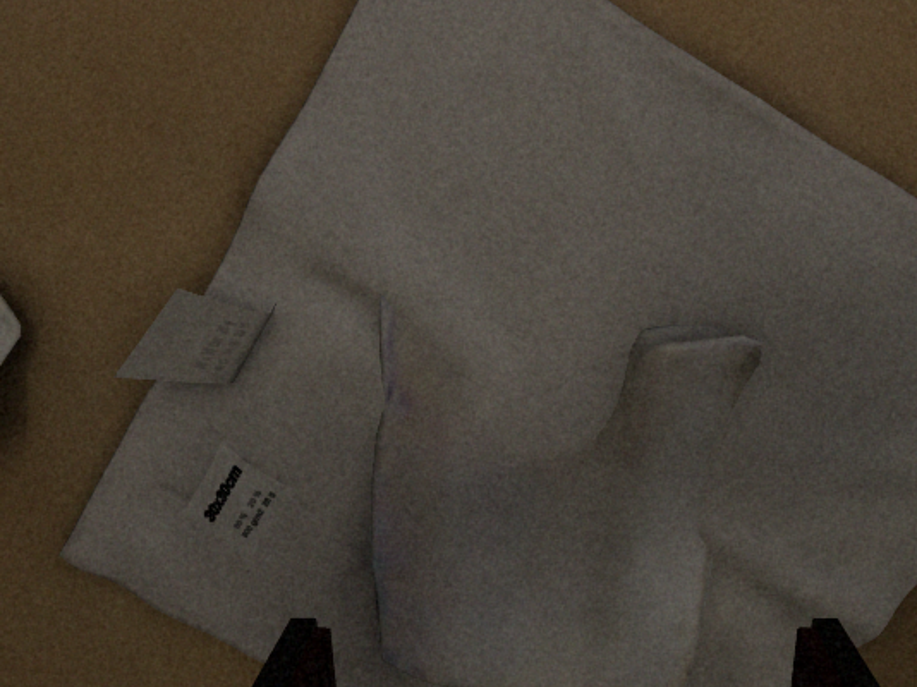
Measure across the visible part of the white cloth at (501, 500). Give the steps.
Physical size ≈ 12.9 cm
Edge pixels: (370, 488), (697, 518)
Size in pixels = √((697 − 370)² + (518 − 488)²) = 328 px
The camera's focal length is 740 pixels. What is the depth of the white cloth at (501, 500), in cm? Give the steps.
Distance = focal length × physical size / size in pixels = 740 × 12.9 / 328 = 29.1 cm
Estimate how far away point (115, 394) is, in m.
0.289
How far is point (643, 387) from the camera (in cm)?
26.8
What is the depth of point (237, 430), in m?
0.286
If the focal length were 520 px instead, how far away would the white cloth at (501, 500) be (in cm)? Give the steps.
Distance = focal length × physical size / size in pixels = 520 × 12.9 / 328 = 20.5 cm
